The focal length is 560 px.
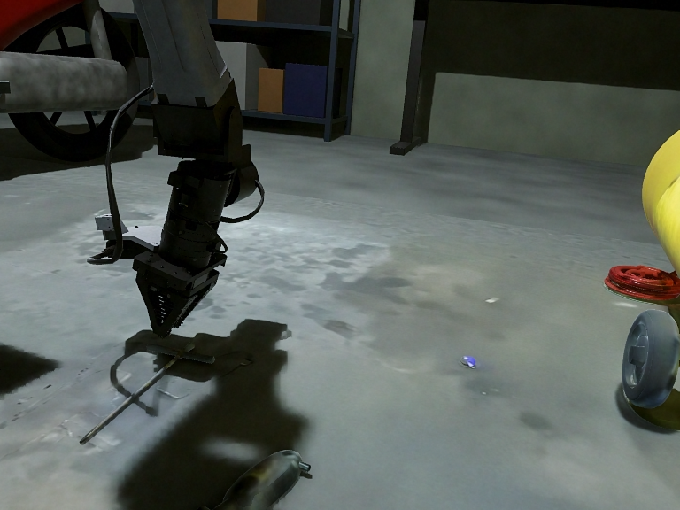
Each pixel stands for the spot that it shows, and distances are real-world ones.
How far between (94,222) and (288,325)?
0.621m

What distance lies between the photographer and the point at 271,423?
22.05 inches

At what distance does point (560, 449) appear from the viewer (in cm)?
55.7

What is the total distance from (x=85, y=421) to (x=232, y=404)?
0.464ft

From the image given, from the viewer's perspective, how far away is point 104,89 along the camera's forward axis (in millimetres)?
1647

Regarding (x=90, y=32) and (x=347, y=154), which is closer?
(x=90, y=32)

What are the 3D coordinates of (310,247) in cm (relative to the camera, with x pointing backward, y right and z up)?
(-113.0, -6.0, 1.5)

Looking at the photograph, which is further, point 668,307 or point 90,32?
point 90,32

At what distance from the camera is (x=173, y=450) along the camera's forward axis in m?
0.510

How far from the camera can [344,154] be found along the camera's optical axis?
2.472 meters

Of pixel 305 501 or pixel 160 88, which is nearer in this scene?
pixel 305 501

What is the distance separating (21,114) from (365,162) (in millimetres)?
1235

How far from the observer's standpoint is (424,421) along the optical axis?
1.915ft

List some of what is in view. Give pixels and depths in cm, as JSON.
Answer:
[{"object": "blue-grey wheel", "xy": [650, 345], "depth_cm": 60.2}]

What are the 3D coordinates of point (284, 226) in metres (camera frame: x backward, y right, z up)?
(-1.267, -0.126, 0.065)

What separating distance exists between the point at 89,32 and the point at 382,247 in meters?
1.137

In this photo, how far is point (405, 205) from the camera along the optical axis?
1.570 meters

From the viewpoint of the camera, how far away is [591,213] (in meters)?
1.668
